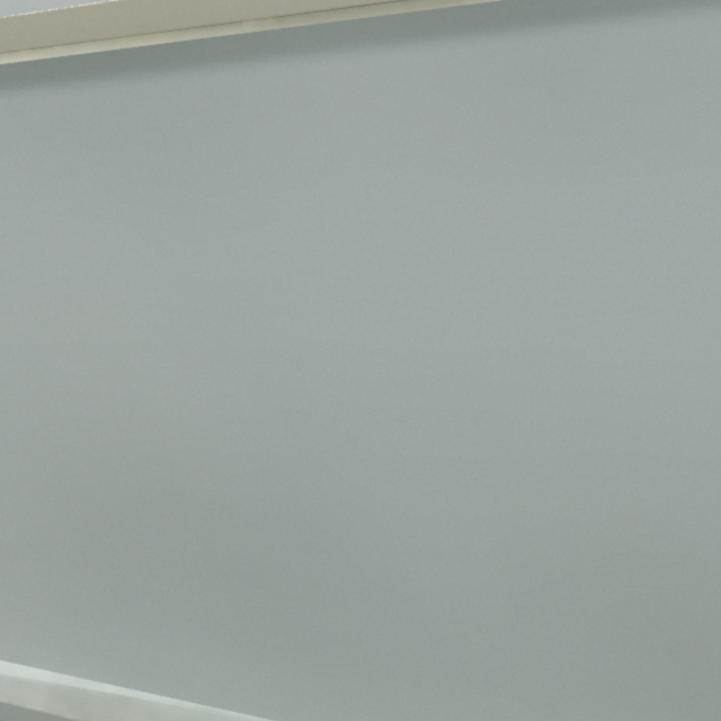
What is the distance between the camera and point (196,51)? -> Depth: 203 millimeters.
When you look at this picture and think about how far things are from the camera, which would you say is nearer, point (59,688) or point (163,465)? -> Point (163,465) is in front.
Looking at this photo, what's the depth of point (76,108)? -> 223 millimeters, roughly.
